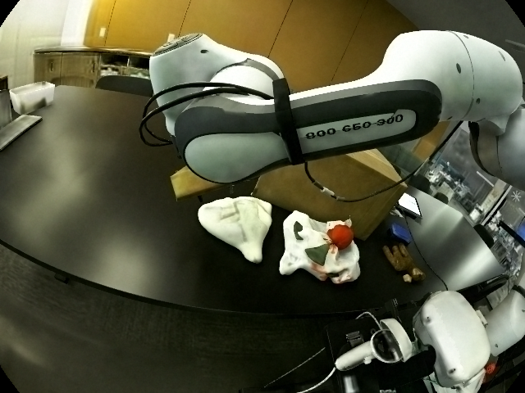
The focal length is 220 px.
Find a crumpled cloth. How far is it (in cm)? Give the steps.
Pixel: (244, 219)
Edge pixels: (198, 215), (266, 233)
Apparent size = sqrt((266 - 198)**2 + (233 - 215)**2) = 70 px
Actual size ~ 17.9 cm
Depth = focal length * actual size / apparent size = 220 * 17.9 / 70 = 56.3 cm
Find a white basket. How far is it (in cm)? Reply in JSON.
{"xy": [42, 96], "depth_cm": 60.7}
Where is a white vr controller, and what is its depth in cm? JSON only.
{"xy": [366, 351], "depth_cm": 26.2}
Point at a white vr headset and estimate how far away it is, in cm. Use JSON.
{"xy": [440, 329], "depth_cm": 19.5}
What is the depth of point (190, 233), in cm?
50.4
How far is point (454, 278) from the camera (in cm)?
78.2
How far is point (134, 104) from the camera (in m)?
1.00
